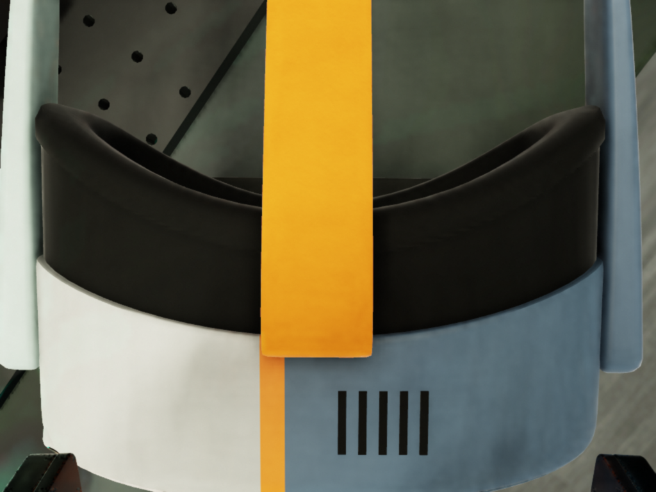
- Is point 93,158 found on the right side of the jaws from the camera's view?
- no
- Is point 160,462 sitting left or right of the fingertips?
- left
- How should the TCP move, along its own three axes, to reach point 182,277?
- left by 3.6 cm; up by 1.5 cm; forward by 4.5 cm
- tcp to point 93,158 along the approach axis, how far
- 5.6 cm
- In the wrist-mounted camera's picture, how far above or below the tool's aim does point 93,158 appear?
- up by 4.2 cm
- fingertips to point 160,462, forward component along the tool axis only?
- 3.2 cm
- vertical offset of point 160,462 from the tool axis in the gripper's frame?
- down by 2.9 cm
